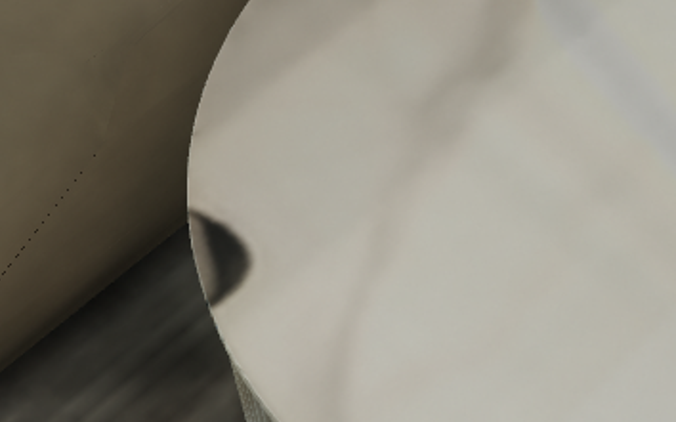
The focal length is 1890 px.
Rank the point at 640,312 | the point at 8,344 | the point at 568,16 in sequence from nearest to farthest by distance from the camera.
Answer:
the point at 640,312 → the point at 568,16 → the point at 8,344

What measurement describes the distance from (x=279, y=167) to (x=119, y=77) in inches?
6.85

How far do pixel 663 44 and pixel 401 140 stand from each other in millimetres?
193

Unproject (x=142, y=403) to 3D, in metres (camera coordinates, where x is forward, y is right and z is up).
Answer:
(1.481, -0.153, -0.151)

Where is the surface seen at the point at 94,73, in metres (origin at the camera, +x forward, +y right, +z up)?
(1.333, -0.172, 0.097)

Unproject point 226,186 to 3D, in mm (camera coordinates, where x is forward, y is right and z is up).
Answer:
(1242, -74, 16)

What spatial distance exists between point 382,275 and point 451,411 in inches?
4.30

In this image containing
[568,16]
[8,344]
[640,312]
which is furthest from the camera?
[8,344]

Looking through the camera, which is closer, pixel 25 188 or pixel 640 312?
pixel 640 312

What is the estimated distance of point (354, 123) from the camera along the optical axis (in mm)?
1264

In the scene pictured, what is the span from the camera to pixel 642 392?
3.655ft

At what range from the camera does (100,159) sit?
1393mm

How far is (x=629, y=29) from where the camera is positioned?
50.85 inches

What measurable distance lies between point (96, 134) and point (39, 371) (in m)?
0.237

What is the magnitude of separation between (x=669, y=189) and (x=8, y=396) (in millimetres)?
579

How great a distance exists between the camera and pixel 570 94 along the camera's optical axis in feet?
4.137

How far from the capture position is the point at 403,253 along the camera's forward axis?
119.4cm

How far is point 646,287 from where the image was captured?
115.9 centimetres

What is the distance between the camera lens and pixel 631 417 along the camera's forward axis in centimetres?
110.4

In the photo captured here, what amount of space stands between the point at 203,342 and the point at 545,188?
0.401 meters

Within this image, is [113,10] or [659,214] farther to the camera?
[113,10]

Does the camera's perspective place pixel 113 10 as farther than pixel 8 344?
No

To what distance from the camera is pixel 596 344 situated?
1.138 m
